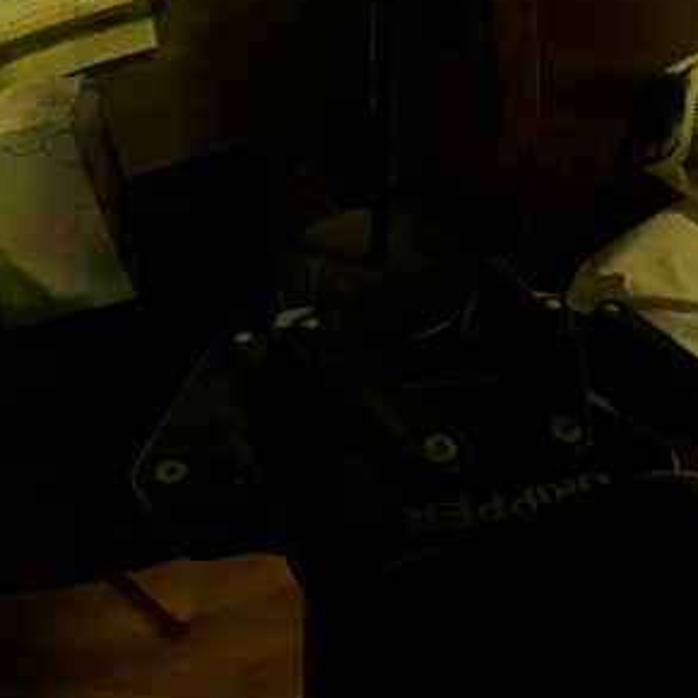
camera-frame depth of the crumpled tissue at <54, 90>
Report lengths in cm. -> The depth is 18.4cm.
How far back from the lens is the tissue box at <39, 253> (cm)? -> Roughly 21.6cm.
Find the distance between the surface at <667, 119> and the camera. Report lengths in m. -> It's roughly 0.355m from the lens.
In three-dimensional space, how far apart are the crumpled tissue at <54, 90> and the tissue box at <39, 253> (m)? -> Roughly 0.103m.
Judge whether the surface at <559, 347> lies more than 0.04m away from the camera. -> Yes
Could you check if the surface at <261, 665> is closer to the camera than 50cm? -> No
